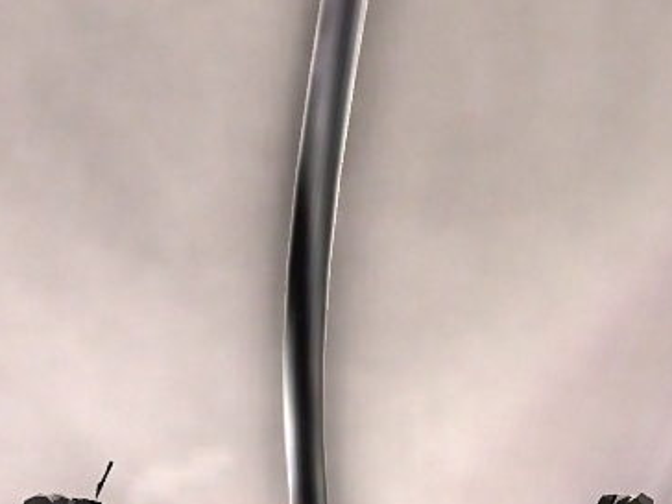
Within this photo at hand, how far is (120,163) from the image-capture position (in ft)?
0.38

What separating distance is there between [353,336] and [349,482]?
0.55 inches

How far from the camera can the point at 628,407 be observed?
122 mm

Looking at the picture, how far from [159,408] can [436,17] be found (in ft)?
0.13

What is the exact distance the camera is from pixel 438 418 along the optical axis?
0.403 feet

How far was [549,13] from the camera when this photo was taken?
0.11 metres

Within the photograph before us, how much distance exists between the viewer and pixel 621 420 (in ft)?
0.40

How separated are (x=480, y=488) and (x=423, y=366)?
0.042 ft

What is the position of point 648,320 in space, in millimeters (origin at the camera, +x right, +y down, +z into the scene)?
(26, 6, 119)

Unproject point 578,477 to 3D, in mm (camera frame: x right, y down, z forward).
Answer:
(21, 19, 125)

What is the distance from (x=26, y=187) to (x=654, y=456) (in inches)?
2.23

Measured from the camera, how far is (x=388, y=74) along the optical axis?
11.1 cm

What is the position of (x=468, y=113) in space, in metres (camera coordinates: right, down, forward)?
(0.010, -0.011, 0.112)

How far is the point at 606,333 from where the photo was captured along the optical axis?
0.12 m

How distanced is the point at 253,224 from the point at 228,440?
20mm

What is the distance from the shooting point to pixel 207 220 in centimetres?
11.6

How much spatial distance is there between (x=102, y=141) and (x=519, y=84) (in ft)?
0.11

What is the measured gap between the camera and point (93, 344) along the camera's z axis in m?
0.12
